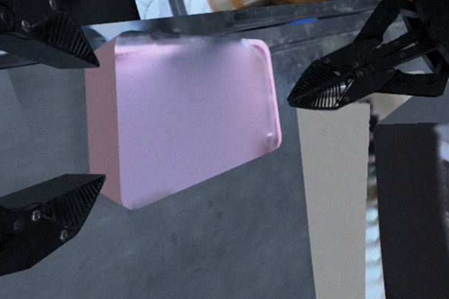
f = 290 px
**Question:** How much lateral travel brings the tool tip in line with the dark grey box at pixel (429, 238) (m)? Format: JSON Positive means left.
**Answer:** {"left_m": -0.326}

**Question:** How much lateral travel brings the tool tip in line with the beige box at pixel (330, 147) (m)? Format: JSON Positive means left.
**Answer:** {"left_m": -0.227}

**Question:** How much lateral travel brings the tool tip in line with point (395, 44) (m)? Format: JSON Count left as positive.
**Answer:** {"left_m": -0.235}

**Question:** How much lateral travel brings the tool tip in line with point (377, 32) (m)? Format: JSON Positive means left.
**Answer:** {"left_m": -0.226}

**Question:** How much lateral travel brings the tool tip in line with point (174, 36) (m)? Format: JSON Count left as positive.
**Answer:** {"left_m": -0.051}

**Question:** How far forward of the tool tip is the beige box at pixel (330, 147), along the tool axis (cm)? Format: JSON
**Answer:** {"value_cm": 22.4}

